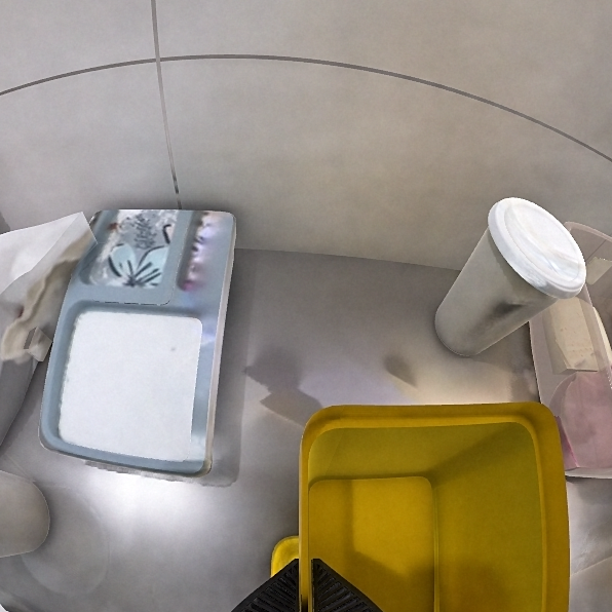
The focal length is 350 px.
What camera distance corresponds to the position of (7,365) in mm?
204

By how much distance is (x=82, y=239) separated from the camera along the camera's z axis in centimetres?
23.1

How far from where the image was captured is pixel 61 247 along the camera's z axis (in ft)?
0.70

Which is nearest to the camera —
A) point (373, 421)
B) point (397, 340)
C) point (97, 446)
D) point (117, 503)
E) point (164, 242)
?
point (373, 421)

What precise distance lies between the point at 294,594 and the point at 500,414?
11.2 cm

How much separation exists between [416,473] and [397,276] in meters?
0.19

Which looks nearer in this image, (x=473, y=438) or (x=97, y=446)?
(x=473, y=438)

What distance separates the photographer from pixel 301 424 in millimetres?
251

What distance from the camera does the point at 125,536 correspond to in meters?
0.19

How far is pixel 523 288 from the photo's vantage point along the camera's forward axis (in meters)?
0.20

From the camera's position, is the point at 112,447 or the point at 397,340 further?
the point at 397,340

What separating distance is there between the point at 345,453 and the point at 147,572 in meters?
0.17

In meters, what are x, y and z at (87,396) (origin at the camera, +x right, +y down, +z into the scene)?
(-0.142, 0.056, 0.192)

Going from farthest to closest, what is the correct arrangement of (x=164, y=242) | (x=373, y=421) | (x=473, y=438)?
(x=164, y=242) > (x=473, y=438) > (x=373, y=421)

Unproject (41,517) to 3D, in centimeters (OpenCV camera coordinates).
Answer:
(-19.3, 14.6, 16.9)

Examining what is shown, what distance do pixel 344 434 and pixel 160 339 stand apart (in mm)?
145

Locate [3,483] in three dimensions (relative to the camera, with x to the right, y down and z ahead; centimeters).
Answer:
(-19.8, 10.9, 14.6)

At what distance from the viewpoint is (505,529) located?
0.13m

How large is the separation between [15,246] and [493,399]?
41.6cm

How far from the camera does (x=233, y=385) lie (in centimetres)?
26.0

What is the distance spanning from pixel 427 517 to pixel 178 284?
23.4 cm

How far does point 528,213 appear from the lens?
0.21 meters

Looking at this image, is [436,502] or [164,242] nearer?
[436,502]
